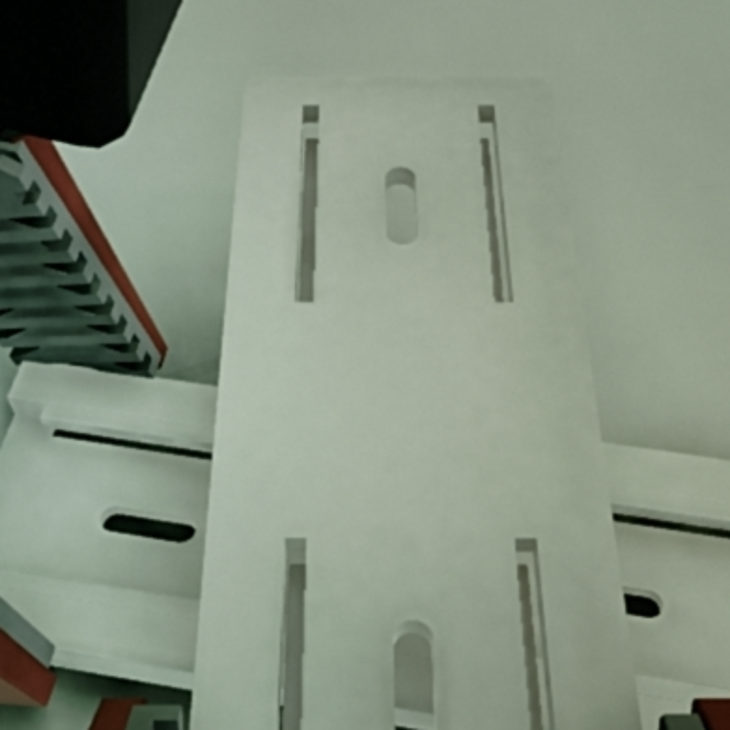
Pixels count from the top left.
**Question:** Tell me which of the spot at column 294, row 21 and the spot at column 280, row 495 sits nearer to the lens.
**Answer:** The spot at column 280, row 495.

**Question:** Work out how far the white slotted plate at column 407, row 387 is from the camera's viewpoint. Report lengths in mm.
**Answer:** 124 millimeters.

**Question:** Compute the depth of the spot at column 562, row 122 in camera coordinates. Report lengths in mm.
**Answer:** 203 millimeters.

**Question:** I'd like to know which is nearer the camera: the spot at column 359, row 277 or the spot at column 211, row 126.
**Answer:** The spot at column 359, row 277.

